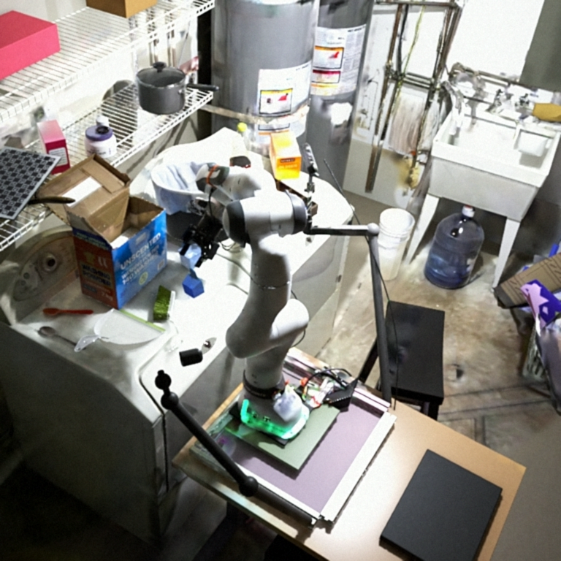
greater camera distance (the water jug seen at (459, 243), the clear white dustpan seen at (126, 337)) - the water jug
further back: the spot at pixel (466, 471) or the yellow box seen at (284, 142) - the yellow box seen at (284, 142)
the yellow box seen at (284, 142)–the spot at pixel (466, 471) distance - 158 centimeters
